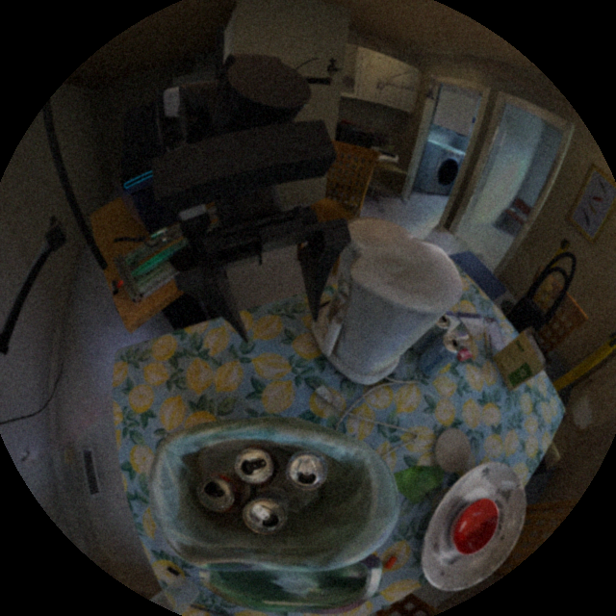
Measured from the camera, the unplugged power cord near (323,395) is 47 cm away.
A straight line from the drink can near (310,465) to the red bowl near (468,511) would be 45 cm long.
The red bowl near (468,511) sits 28 cm from the camera.
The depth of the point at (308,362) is 54 cm.
